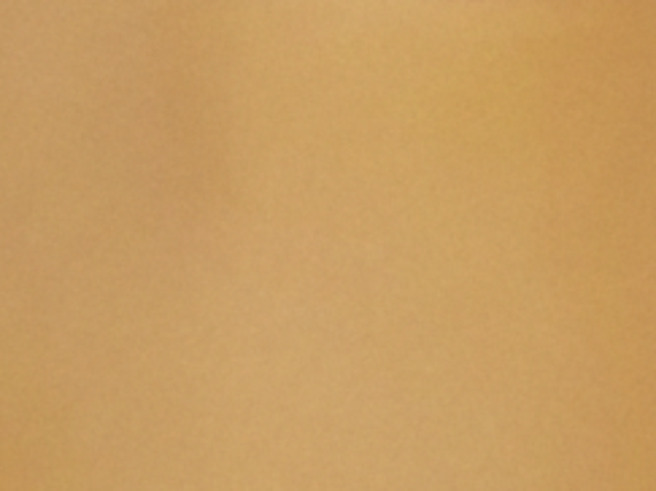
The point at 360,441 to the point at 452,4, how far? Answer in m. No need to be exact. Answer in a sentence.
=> The real-world distance between the point at 360,441 and the point at 452,4 is approximately 0.05 m.
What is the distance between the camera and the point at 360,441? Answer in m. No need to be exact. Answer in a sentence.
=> The camera sees the point at 360,441 at a depth of 0.16 m.
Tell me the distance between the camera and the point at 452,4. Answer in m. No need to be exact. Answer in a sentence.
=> The camera sees the point at 452,4 at a depth of 0.16 m.
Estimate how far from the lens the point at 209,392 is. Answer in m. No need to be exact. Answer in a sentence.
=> The distance between the lens and the point at 209,392 is 0.16 m.
